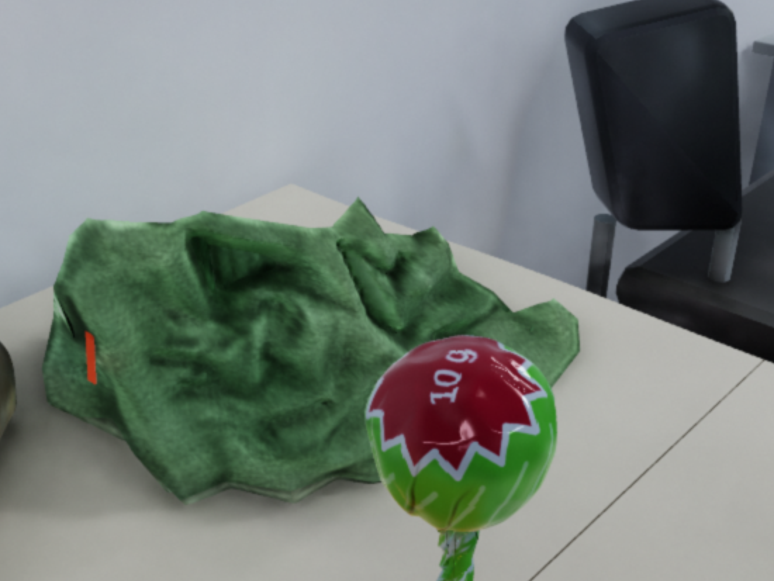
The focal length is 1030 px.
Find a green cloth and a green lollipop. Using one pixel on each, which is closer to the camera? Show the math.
Green cloth: pixel (140, 290), depth ~ 55.0 cm
Green lollipop: pixel (489, 433), depth ~ 13.4 cm
Comparison: 13.4 < 55.0
Closer to the camera: green lollipop
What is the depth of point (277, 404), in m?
0.52
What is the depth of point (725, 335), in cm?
99.7
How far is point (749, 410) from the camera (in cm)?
60.6
